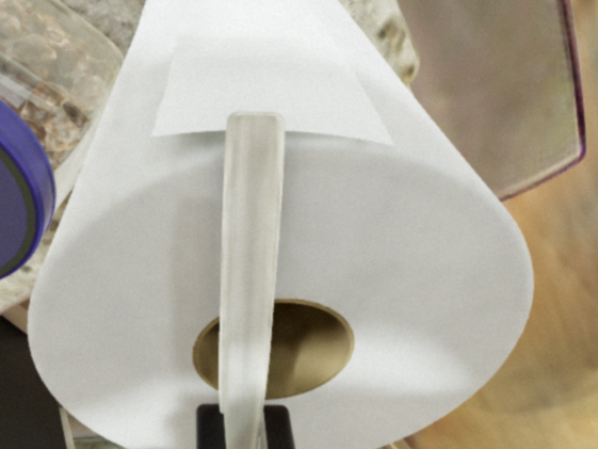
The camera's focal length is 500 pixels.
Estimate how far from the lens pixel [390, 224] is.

11.6 centimeters

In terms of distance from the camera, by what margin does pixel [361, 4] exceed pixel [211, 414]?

24.4 centimeters

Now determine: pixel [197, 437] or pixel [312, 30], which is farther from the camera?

pixel [312, 30]

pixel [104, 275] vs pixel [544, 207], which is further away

pixel [544, 207]

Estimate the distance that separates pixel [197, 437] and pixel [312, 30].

12.7 centimeters

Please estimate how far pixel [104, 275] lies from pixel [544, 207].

186.4 centimeters

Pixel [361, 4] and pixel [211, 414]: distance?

32.0 centimeters

